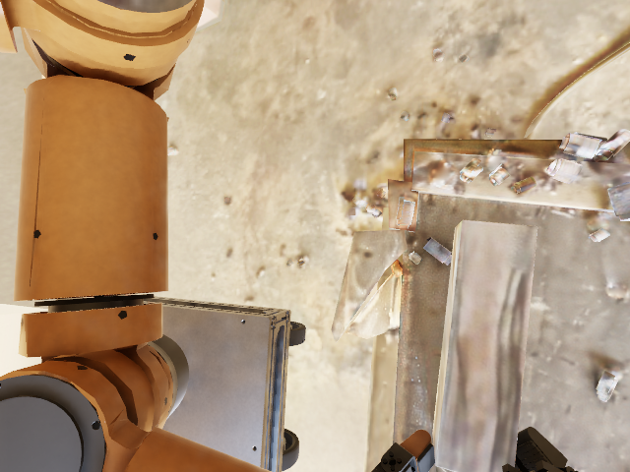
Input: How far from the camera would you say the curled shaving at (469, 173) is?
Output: ~0.330 metres
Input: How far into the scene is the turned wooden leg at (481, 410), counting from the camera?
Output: ~0.265 metres
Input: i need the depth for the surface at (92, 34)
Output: ~0.176 metres
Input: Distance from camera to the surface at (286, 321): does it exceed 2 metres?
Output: no
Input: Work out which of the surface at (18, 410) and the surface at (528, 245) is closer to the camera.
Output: the surface at (18, 410)
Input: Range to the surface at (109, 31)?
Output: ~0.180 metres
